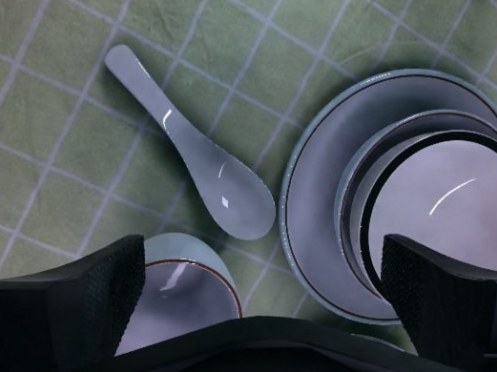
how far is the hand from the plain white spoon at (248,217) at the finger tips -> 8.8 cm
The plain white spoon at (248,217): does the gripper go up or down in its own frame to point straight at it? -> down
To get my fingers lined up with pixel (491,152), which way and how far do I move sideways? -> right 13.3 cm
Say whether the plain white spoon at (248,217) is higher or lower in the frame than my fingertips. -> higher
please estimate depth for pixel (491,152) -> 23.1 cm
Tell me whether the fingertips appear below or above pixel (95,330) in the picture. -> above
